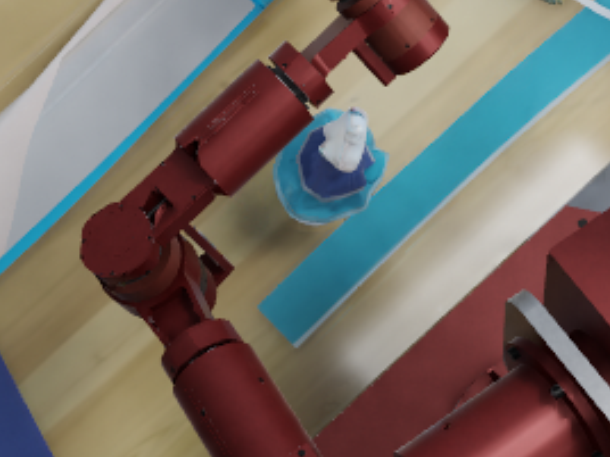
Operator: If you measured straight from the surface at (520, 280) to the surface at (451, 171) with a ruler, what would you get in feet? Round it.
Robot: 2ft
Operator: is the camera less than 2.6ft away from the surface at (413, 453)
(yes/no)
Robot: No
Operator: Which has the lower depth value, the surface at (520, 280) or the surface at (451, 171)?
Robot: The surface at (451, 171)
Operator: The surface at (267, 417) is how far from the camera in feet? Round it.
Robot: 5ft
Operator: camera to the surface at (567, 285) distance pls
Report lengths in feet. Round it.
Robot: 5ft
Operator: The surface at (413, 453) and the surface at (267, 130): distance in feet? Round it.
Robot: 1ft
Operator: Estimate how far from the lens the surface at (504, 424) is. Report lengths in feet. Round it.
Robot: 5ft
